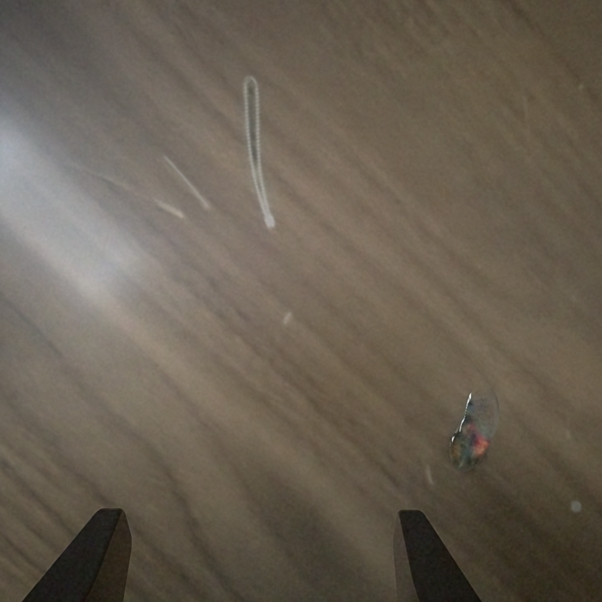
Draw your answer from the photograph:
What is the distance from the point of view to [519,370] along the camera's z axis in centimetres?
17.8

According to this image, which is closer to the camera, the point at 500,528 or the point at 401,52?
the point at 401,52

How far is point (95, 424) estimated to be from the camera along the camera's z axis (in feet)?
0.527

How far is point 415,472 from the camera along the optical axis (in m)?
0.177

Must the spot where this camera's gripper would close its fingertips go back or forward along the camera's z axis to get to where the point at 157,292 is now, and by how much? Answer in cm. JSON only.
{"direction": "forward", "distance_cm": 5.6}

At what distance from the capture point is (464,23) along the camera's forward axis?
162mm

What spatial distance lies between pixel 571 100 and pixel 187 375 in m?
0.135

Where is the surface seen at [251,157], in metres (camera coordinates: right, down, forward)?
(-0.013, -0.038, 0.158)

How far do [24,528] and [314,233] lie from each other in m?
0.114

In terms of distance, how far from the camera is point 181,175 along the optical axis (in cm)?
15.6

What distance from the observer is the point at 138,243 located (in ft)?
0.513

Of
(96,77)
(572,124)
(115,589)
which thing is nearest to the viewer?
(115,589)

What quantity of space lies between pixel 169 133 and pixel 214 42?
26 millimetres

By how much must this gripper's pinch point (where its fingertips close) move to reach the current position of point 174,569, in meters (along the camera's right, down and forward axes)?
(-0.030, 0.038, 0.067)

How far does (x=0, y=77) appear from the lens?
146 mm

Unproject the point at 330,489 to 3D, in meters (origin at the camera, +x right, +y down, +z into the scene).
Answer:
(0.009, 0.056, 0.174)

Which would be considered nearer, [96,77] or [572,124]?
[96,77]

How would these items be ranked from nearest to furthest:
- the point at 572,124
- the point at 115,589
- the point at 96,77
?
the point at 115,589, the point at 96,77, the point at 572,124

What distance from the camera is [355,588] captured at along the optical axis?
17.9cm

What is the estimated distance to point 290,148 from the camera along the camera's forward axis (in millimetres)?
159

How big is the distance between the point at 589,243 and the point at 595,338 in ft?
0.097

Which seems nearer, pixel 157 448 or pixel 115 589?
pixel 115 589

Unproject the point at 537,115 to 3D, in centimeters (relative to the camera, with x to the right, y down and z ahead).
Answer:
(6.8, -5.3, 16.8)

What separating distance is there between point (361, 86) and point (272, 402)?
0.091 meters

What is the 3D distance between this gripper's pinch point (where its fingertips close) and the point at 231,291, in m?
0.074

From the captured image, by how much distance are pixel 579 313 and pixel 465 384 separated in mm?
41

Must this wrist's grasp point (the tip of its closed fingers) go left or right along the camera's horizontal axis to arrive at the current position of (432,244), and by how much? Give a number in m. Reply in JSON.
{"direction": "right", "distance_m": 0.044}
